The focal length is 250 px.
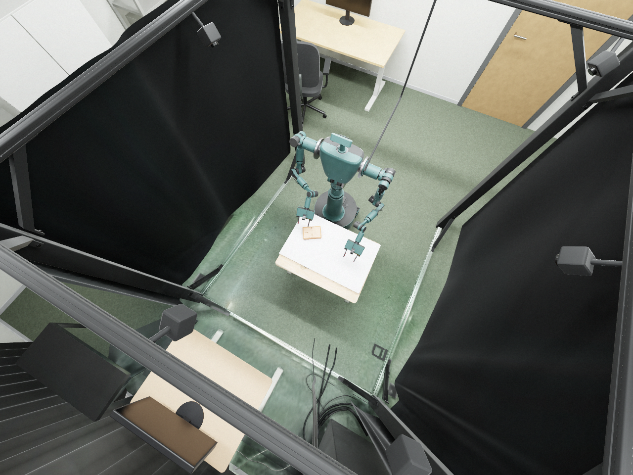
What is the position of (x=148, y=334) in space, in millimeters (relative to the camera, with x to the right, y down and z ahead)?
(-1739, 999, 2597)

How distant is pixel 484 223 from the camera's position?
2.242m

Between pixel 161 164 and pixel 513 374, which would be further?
pixel 161 164

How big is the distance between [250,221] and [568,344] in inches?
110.72

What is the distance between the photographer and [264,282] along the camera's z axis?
2801 mm

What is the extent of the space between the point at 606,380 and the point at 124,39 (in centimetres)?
214.6

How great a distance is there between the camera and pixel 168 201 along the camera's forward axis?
1.840 meters

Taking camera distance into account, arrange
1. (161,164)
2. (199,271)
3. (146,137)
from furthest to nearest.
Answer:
(199,271) > (161,164) > (146,137)

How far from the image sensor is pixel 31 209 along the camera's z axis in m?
1.045

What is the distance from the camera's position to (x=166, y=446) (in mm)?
1300

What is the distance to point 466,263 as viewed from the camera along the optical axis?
7.467ft

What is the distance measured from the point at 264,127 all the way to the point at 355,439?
292.1 cm

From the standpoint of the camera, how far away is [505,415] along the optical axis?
3.310 feet

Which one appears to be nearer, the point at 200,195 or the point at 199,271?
the point at 200,195

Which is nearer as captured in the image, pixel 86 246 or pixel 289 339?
pixel 86 246

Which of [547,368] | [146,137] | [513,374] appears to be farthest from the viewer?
[146,137]

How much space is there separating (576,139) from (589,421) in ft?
4.915

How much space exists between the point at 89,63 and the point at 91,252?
1015 millimetres

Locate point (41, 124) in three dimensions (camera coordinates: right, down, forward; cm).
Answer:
(-102.8, -42.2, 93.9)

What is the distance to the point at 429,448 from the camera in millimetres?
1426

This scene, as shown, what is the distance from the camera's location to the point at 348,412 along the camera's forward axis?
236.3 cm

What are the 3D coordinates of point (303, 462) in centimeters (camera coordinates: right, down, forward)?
(-2.8, 50.1, 55.9)

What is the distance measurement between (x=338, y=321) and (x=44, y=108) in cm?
252.1
